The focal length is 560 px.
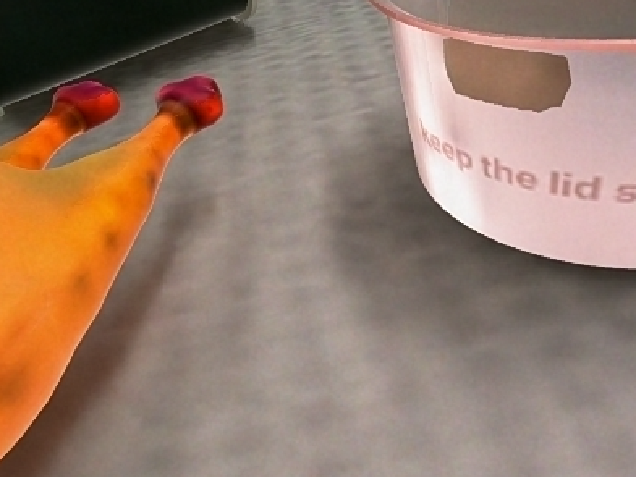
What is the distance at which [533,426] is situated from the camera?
0.225 feet

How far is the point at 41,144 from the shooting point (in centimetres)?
10.4

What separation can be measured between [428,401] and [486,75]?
0.139ft

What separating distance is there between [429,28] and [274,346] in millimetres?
50

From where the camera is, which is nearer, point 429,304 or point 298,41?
point 429,304

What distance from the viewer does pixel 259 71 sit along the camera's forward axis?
0.567ft

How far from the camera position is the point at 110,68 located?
0.201 metres

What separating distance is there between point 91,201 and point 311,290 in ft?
0.124

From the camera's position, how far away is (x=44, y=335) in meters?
0.068

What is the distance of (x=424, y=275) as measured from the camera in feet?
0.303

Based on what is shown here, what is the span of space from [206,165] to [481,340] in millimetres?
81

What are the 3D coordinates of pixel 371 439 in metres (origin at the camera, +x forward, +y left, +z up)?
(0.071, -0.007, -0.026)

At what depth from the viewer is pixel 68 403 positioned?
3.38 inches

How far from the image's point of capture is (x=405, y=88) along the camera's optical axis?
3.61 inches

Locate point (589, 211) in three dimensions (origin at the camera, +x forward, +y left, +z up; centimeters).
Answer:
(7.4, -3.6, 0.4)

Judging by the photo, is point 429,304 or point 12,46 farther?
point 12,46

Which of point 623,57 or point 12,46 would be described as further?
point 12,46

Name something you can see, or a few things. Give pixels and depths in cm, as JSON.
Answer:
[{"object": "round tub", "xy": [483, 81], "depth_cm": 7.0}]
